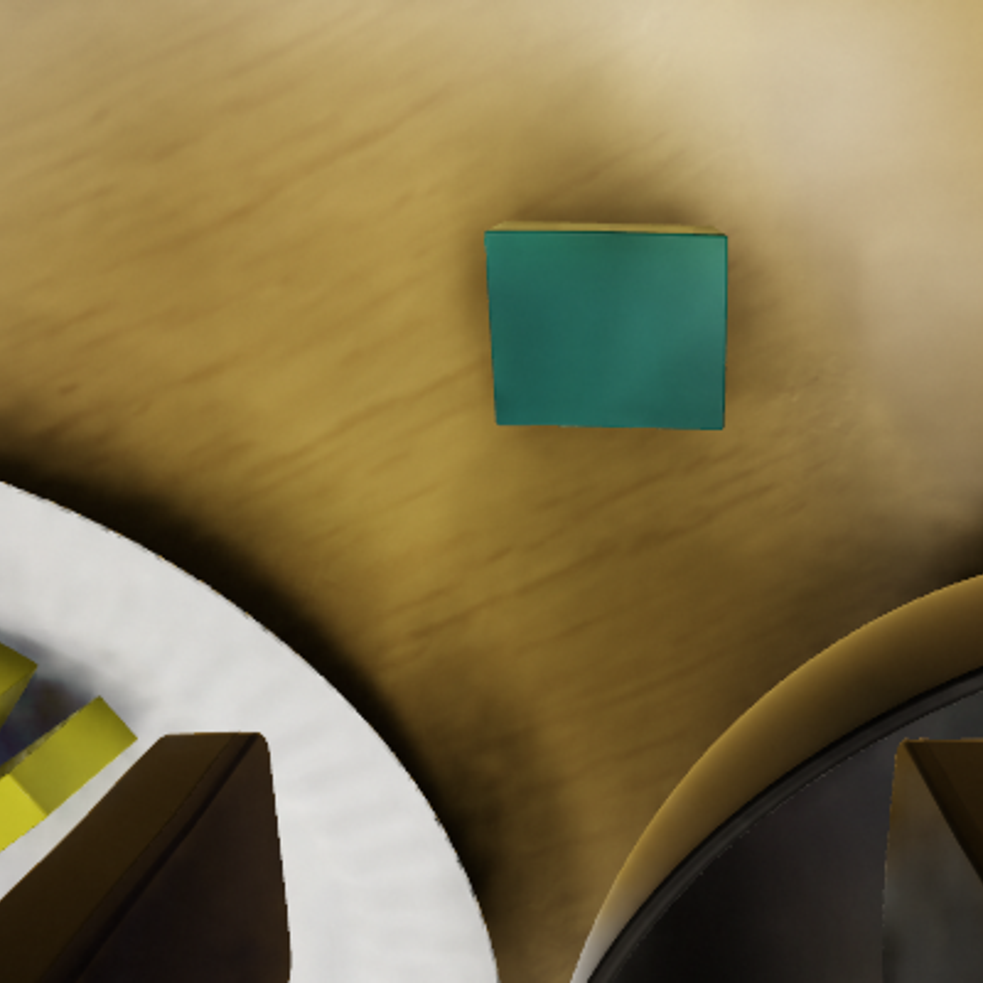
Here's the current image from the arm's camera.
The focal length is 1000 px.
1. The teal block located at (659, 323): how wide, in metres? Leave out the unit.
0.032
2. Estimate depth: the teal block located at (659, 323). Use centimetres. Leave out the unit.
13.3
